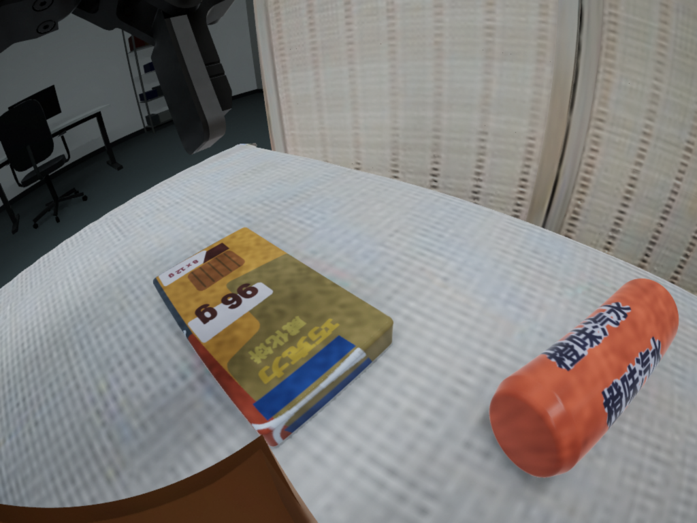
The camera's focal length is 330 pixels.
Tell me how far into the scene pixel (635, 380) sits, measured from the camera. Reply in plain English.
The camera depth at pixel (635, 380) is 104 mm.
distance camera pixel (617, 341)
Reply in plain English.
In camera coordinates, pixel (617, 341) has a depth of 113 mm.
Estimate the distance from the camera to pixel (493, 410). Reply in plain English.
Along the camera's viewing axis, pixel (493, 410) is 129 mm out.
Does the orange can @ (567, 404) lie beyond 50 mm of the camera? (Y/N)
Y
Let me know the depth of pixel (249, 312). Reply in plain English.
Measured from the camera, pixel (249, 312) is 189 mm away.
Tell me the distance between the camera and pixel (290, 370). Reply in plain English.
The camera is separated from pixel (290, 370) by 156 mm.
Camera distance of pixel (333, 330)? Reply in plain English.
The range from the camera to pixel (333, 330) is 175 mm.
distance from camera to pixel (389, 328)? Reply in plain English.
The z-distance from the camera to pixel (389, 328) is 178 mm.
